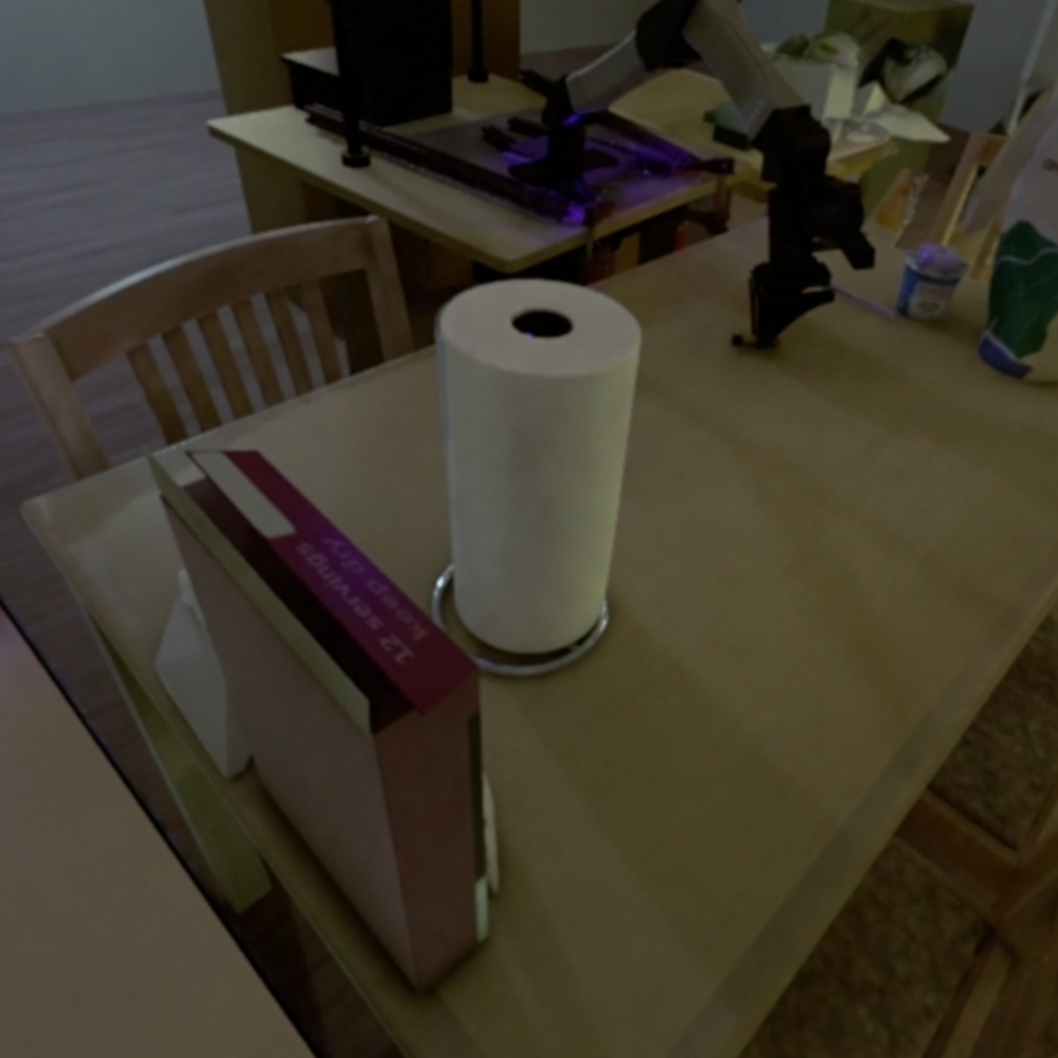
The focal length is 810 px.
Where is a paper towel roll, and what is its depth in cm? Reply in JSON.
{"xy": [565, 457], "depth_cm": 54.2}
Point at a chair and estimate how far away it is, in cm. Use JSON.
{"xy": [342, 245], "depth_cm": 107.2}
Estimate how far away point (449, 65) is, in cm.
160.2
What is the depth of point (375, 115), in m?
1.512
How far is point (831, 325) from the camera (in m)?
1.197
